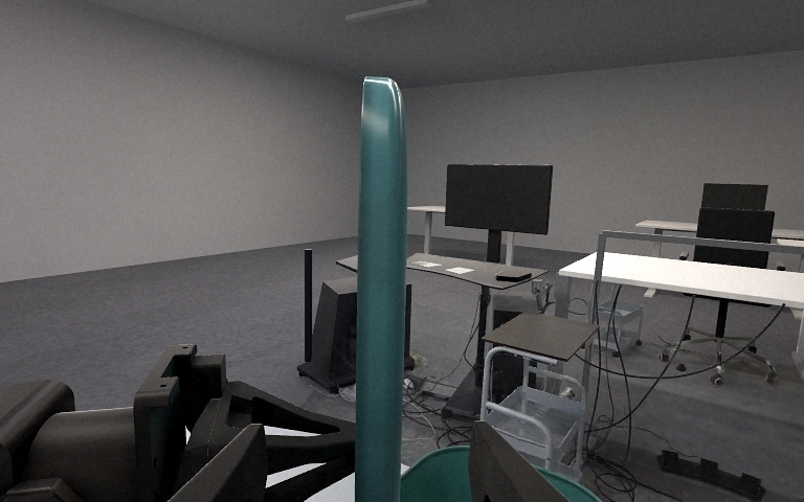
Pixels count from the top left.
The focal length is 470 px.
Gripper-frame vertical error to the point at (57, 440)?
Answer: down 7 cm
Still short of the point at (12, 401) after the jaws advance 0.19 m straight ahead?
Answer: no
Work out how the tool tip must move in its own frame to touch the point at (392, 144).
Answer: right 1 cm, up 6 cm and forward 3 cm
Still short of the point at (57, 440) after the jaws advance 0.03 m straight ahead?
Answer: yes
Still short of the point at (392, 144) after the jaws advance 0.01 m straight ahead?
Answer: yes
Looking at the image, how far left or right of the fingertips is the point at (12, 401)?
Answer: left 16 cm
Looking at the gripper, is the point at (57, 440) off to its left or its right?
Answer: left
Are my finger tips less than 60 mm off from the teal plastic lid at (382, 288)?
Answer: yes
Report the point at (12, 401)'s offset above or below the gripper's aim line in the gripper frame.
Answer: down 6 cm
